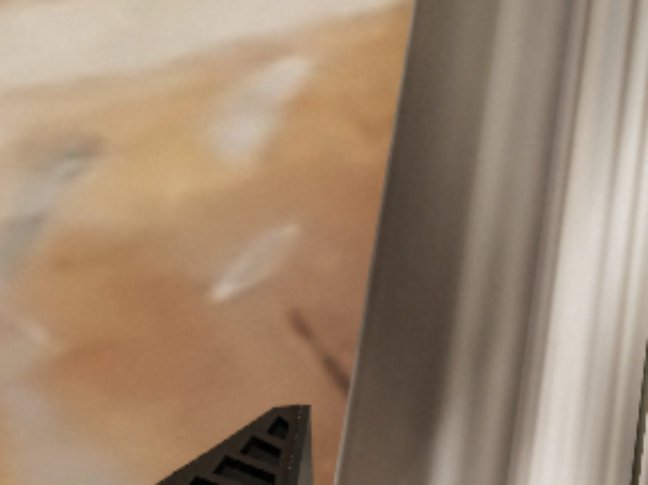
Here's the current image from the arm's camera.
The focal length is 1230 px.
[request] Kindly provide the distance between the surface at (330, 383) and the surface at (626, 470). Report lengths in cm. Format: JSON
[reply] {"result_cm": 7.0}
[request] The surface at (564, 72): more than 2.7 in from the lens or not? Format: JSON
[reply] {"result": true}
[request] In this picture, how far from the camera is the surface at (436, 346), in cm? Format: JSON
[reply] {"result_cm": 15.8}
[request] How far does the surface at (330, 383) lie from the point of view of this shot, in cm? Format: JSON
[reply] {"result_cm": 21.0}
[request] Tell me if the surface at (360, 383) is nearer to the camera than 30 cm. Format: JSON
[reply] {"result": true}
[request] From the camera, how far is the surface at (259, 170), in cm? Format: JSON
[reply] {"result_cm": 21.8}
